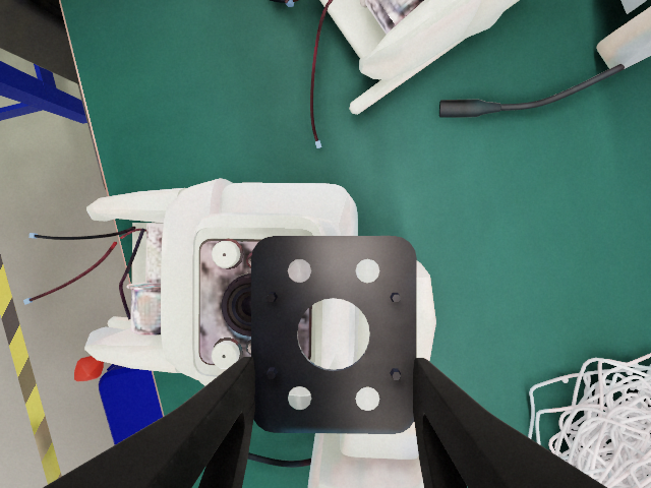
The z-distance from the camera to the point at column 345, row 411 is four inches.
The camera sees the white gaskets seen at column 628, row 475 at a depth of nine inches.
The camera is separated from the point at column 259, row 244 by four inches.
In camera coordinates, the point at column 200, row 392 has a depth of three inches.
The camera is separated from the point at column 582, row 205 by nine inches.
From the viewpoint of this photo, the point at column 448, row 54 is nine inches away.
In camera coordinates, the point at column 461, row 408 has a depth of three inches.
